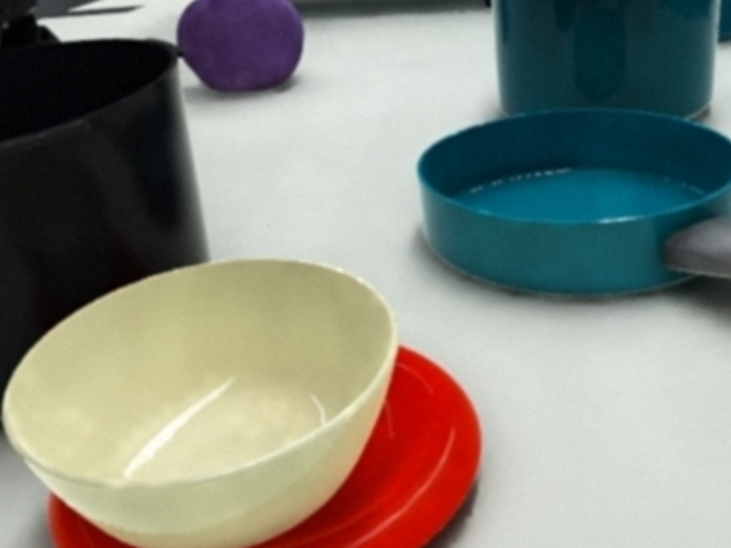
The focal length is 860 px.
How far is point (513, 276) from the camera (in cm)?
27.4
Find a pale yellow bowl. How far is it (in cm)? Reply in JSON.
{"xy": [217, 460], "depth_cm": 19.9}
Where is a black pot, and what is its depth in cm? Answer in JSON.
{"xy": [15, 216], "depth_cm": 21.2}
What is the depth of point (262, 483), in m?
0.149
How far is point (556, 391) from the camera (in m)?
0.226
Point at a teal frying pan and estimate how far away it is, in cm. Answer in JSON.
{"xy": [679, 204], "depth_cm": 32.4}
